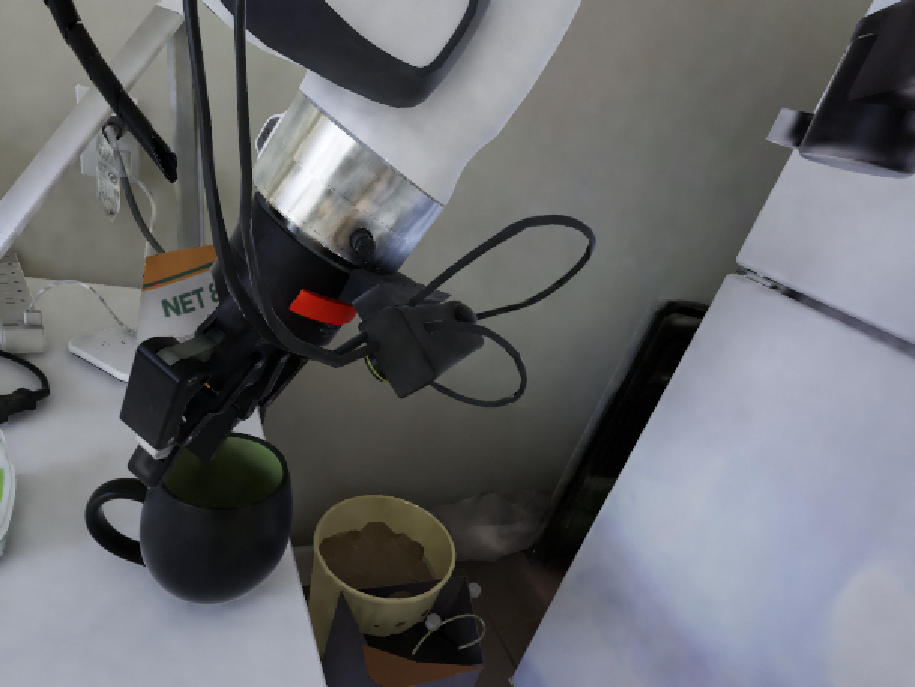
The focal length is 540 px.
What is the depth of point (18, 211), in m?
0.47
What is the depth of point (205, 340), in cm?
26.8
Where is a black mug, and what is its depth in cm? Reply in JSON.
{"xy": [208, 522], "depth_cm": 35.3}
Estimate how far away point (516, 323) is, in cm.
118.9
